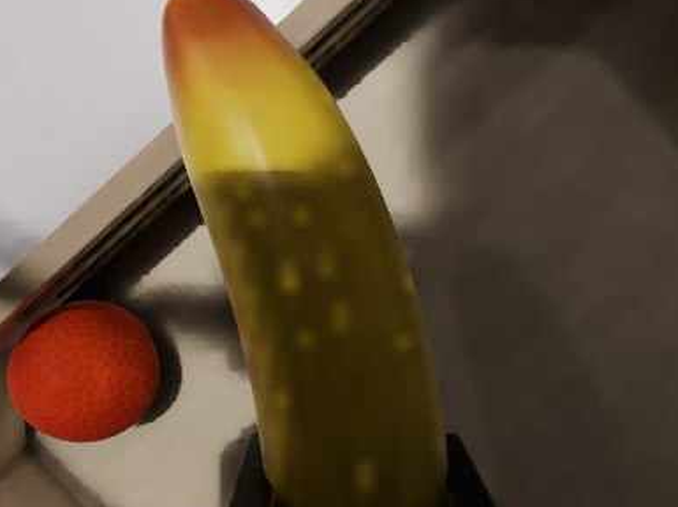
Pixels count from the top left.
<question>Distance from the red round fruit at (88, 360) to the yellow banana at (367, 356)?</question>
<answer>About 10.6 cm.</answer>
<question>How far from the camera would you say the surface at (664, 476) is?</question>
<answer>Looks like 21.4 cm.</answer>
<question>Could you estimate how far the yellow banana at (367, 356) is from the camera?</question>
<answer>The camera is 9.5 cm from the yellow banana at (367, 356).</answer>
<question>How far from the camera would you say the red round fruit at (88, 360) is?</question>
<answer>Approximately 16.7 cm.</answer>
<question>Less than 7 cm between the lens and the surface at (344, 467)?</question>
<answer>Nope</answer>
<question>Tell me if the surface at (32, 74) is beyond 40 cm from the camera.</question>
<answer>Nope</answer>
